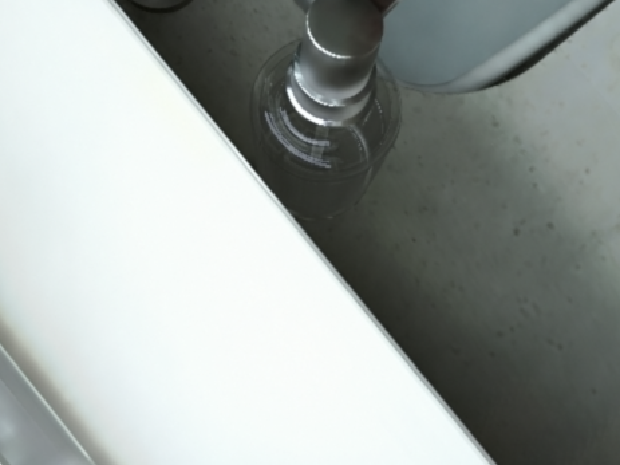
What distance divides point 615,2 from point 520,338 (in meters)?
0.234

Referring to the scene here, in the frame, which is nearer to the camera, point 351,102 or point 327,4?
point 327,4

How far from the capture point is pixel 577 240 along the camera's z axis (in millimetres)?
422

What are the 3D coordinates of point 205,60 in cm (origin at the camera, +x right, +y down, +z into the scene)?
(-6.3, -10.5, 42.7)

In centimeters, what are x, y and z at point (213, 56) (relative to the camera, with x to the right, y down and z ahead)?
(-5.8, -10.8, 42.7)

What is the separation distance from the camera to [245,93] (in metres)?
0.425

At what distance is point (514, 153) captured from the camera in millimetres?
427

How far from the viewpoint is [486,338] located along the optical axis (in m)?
0.411

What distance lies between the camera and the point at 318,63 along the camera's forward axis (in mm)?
239

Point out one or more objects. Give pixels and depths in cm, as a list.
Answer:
- clear soap dispenser (307, 150): 29.7 cm

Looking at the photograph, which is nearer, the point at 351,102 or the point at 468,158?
the point at 351,102

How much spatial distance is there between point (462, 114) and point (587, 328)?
0.153 metres

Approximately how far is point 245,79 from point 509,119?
0.167 meters

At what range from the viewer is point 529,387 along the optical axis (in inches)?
16.09

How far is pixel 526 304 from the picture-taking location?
415 millimetres

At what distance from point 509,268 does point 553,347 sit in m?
0.054

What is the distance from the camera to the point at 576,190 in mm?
426
